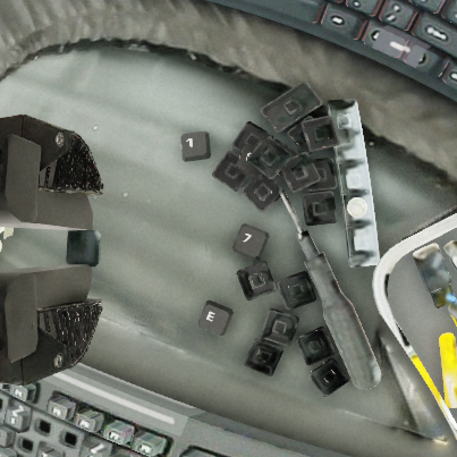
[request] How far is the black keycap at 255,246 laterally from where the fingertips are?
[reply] 8.0cm right.
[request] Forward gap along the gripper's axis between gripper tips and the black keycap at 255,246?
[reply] About 3.9cm.
